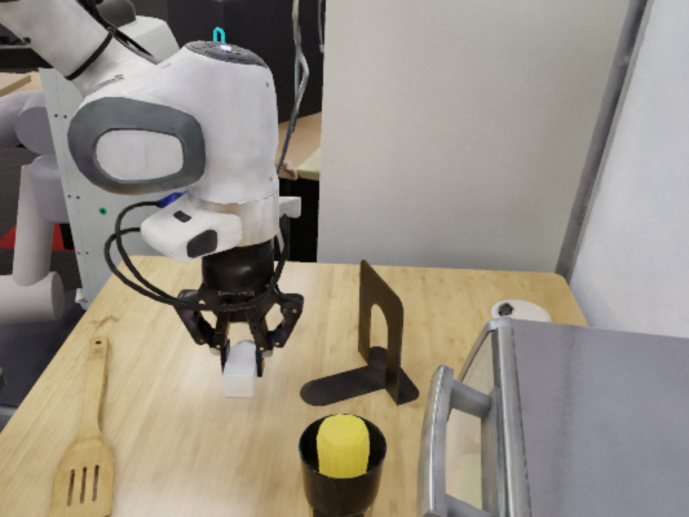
> Is the small white container seen at (242, 356) at less than 52 cm from the camera?
No.
> Give the depth of the spot at (497, 349) relative to the camera. Answer in a sentence.
The spot at (497, 349) sits 48.9 cm from the camera.
> how far between the small white container seen at (242, 356) and the spot at (503, 468)
Answer in a sentence.
The actual distance between the small white container seen at (242, 356) and the spot at (503, 468) is close to 39.1 cm.
> depth from camera for the wooden slotted spatula seen at (83, 453)
Answer in a sentence.
The wooden slotted spatula seen at (83, 453) has a depth from the camera of 69.1 cm.
